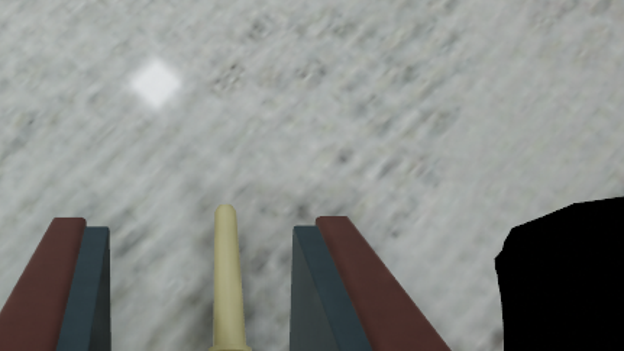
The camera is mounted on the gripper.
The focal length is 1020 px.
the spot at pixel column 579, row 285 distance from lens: 0.018 m
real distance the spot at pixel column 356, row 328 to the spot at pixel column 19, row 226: 0.077 m
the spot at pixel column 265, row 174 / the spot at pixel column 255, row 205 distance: 0.006 m
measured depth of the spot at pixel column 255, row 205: 0.165 m
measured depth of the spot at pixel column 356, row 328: 0.101 m
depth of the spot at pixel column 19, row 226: 0.159 m
